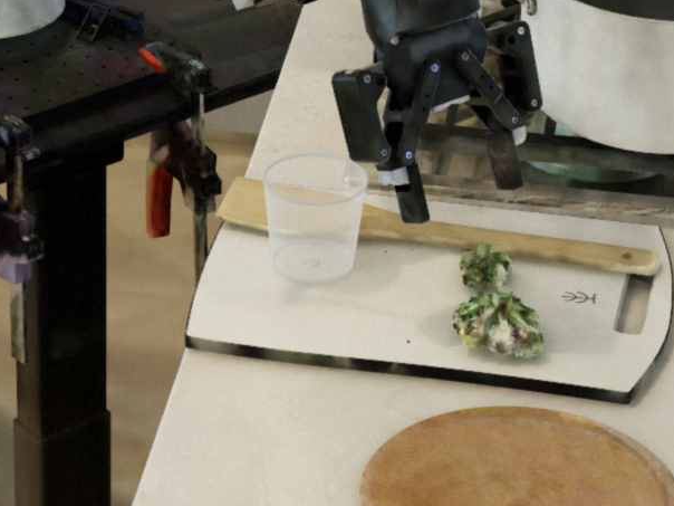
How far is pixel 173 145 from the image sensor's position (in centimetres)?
258.7

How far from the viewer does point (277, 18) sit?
2.69 m

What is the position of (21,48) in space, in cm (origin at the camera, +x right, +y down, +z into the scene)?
(-28.8, -18.7, 259.8)

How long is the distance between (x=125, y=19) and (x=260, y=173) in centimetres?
62.1

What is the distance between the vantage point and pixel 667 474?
170.5 cm

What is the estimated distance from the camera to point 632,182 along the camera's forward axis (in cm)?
205.9

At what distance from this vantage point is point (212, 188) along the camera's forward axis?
2.55 metres

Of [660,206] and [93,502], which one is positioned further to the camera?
[93,502]

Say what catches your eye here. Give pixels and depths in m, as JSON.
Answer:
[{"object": "broccoli floret", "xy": [502, 331], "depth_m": 1.789}, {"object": "wooden spatula", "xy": [615, 256], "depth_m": 1.903}, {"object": "small clear cup", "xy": [315, 184], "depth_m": 1.901}]

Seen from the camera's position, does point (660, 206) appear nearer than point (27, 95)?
Yes

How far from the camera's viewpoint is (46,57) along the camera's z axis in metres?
2.58

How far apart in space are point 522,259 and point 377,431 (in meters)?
0.22

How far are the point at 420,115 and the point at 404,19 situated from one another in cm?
6.1

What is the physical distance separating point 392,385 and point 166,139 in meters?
0.85

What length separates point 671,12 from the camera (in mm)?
2091

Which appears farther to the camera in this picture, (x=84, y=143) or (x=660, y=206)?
(x=84, y=143)

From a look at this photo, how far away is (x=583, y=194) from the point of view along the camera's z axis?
199.8 cm

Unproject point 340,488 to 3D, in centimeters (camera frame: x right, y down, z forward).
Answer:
(0.2, 14.0, 168.9)
